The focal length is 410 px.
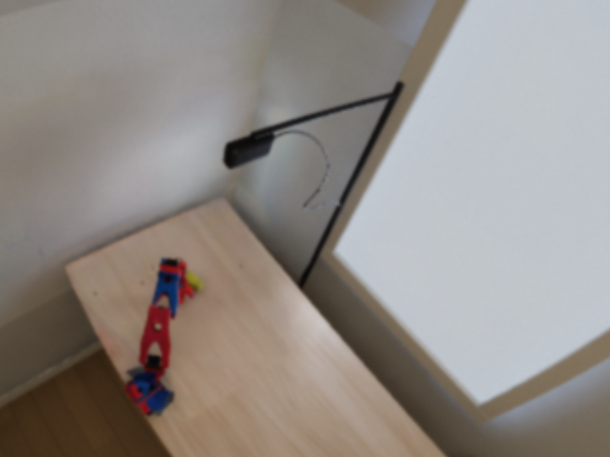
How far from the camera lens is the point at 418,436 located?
3.390 ft

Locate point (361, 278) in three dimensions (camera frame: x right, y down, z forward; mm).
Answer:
(176, 154, 1253)

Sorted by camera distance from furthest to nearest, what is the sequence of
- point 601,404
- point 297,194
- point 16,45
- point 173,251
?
point 297,194 → point 173,251 → point 601,404 → point 16,45

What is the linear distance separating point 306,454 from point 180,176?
2.963 feet

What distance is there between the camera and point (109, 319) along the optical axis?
3.346ft

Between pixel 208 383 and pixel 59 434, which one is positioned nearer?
pixel 208 383

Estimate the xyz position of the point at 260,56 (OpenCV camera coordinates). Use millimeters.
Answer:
(-130, -497, 1108)

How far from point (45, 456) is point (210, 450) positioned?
3.290ft

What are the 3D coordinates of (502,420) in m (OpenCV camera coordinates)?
(0.587, 0.570, 1.029)

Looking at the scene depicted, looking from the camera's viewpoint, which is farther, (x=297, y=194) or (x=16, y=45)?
(x=297, y=194)

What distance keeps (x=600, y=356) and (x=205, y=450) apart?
3.130ft

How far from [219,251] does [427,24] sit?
34.62 inches

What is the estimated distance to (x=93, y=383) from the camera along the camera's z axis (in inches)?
60.35

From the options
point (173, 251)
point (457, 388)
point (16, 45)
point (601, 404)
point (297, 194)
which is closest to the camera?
point (16, 45)

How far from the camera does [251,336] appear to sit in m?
1.109

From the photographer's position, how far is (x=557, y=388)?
84.9 cm

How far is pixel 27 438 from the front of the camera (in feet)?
4.206

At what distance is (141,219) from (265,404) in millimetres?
708

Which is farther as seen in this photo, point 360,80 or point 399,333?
point 399,333

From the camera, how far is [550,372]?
83.2cm

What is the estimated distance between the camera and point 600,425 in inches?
30.40

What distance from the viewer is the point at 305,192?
128.5 centimetres

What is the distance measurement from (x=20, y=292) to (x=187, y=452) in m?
0.718
